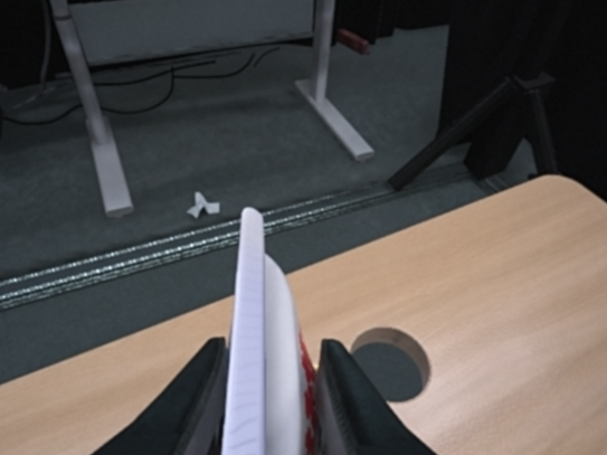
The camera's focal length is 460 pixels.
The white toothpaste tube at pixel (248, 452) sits 6 centimeters from the camera.
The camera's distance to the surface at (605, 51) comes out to 126 centimeters.
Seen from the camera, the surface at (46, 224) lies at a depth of 118 centimeters.
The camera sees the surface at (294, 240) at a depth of 121 centimeters.
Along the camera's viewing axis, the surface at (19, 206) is 122 centimeters out.
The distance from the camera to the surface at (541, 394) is 27 centimeters.
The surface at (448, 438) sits 25 centimeters from the camera.
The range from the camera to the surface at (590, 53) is 131 centimeters.
